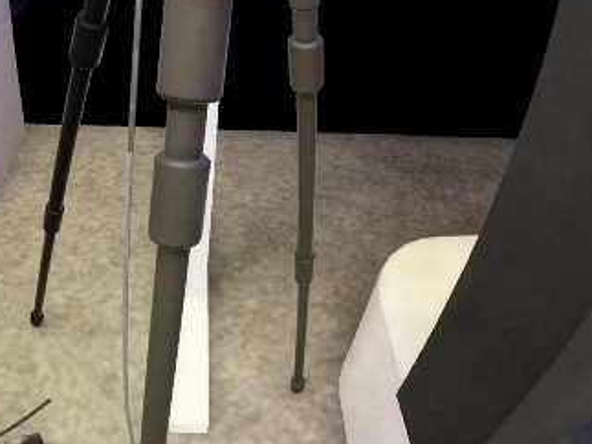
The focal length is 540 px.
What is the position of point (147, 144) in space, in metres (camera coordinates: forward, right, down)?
(1.460, -0.419, -0.218)

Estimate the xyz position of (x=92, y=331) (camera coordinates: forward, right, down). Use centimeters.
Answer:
(95.7, -37.6, 21.8)

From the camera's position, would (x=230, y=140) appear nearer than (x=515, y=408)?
No

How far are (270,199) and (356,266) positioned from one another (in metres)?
0.295

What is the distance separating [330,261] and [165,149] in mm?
953

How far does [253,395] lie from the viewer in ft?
3.025

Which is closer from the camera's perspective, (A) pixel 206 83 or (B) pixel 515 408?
(A) pixel 206 83

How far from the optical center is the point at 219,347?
3.241 feet

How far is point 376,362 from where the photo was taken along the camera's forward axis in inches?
28.83

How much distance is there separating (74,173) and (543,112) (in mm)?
1216

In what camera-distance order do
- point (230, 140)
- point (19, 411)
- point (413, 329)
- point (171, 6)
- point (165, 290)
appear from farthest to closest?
point (230, 140), point (19, 411), point (413, 329), point (165, 290), point (171, 6)

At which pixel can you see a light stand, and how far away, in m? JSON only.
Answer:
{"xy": [202, 6], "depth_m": 0.243}

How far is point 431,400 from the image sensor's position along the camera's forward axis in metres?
0.527

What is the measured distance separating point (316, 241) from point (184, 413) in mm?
547

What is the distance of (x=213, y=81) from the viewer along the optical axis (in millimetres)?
263

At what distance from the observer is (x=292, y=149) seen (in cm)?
154.2

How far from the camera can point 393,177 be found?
1.504 metres

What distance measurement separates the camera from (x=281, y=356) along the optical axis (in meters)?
0.996
